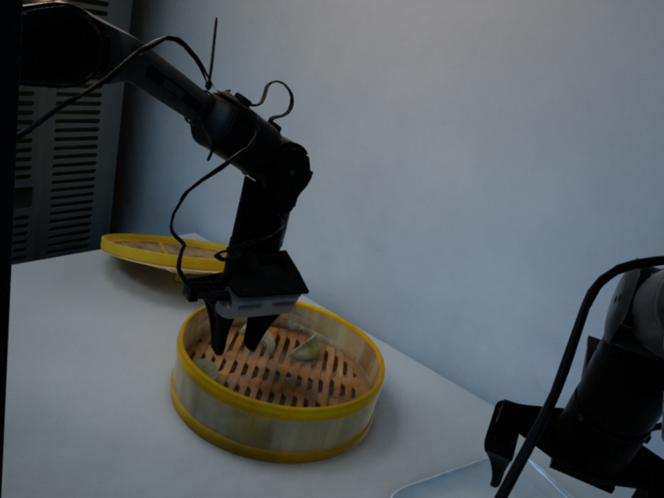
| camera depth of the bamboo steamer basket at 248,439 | 674 mm |
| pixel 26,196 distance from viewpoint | 1112 mm |
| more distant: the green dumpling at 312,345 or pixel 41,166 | pixel 41,166 |
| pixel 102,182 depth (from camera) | 1214 mm |
